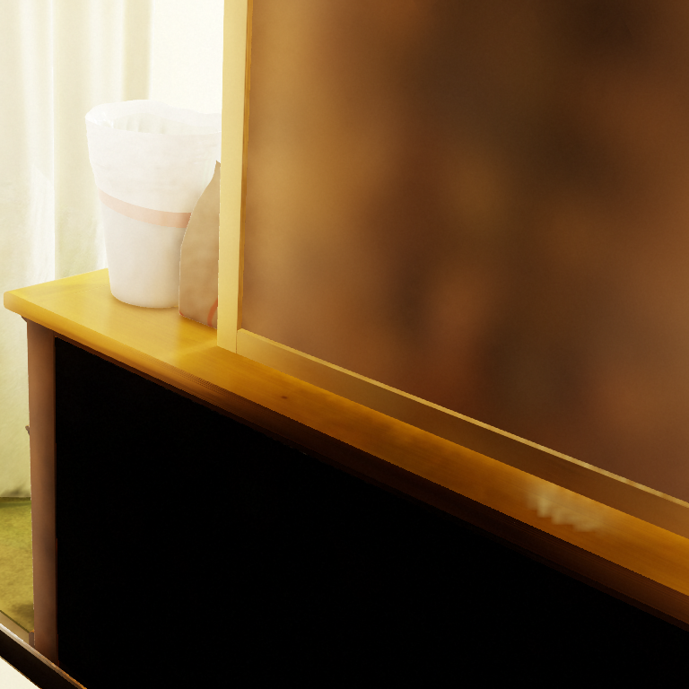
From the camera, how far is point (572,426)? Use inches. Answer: ~39.5in
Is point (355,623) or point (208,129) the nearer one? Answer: point (355,623)
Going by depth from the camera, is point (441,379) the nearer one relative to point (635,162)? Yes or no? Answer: no
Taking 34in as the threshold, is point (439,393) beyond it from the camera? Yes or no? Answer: yes
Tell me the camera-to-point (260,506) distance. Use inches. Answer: ~47.2in
